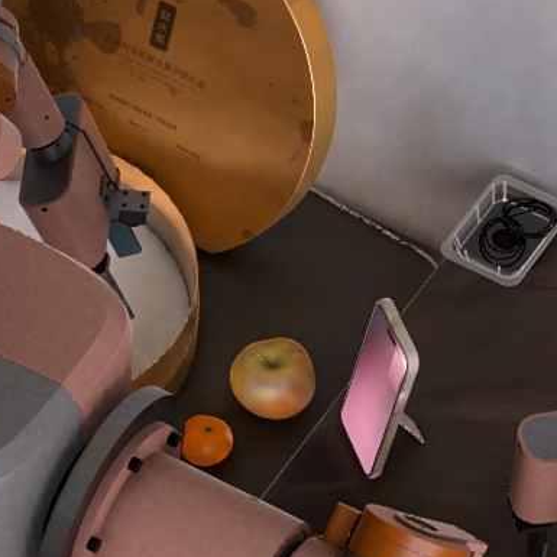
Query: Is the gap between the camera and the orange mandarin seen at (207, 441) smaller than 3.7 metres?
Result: yes
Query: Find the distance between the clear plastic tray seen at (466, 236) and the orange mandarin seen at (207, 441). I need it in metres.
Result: approx. 0.30 metres
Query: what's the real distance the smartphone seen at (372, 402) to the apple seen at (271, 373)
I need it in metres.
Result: approx. 0.20 metres
